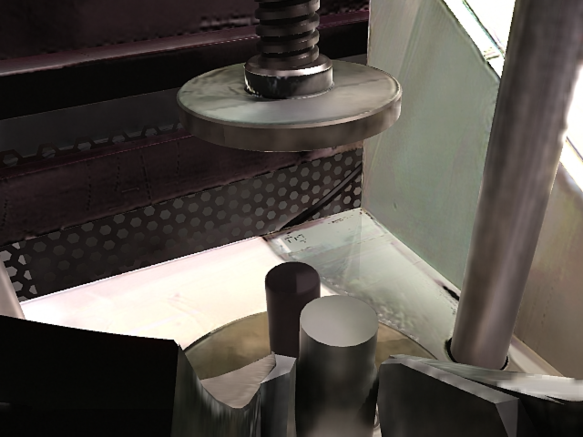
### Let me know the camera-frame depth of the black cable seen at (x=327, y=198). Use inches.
Relative to the camera, the black cable seen at (x=327, y=198) sits at a depth of 15.2 inches.

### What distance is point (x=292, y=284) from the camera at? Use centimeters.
The distance between the lens and point (x=292, y=284) is 15.9 centimeters.

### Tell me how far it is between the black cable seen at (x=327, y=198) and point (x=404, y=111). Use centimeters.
A straight line from the black cable seen at (x=327, y=198) to point (x=404, y=111) would be 11.9 centimeters long.

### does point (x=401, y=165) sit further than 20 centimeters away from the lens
Yes.

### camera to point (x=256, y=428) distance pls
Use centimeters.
Point (x=256, y=428) sits 4.5 centimeters from the camera.

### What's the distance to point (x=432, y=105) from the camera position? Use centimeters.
The camera is separated from point (x=432, y=105) by 25.8 centimeters.

